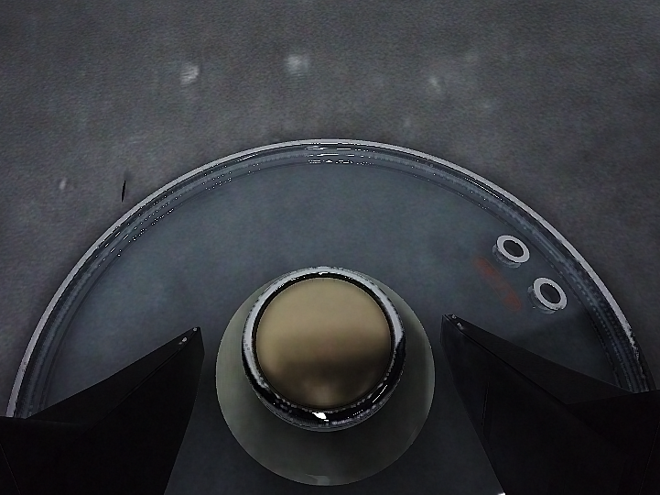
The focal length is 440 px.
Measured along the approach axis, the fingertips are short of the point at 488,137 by 4.6 inches.
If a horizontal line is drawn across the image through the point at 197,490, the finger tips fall above it.
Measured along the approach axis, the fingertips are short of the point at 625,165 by 3.9 inches.
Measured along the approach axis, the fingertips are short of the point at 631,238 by 2.7 inches.
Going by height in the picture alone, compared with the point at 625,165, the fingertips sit lower.
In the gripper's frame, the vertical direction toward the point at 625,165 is up.
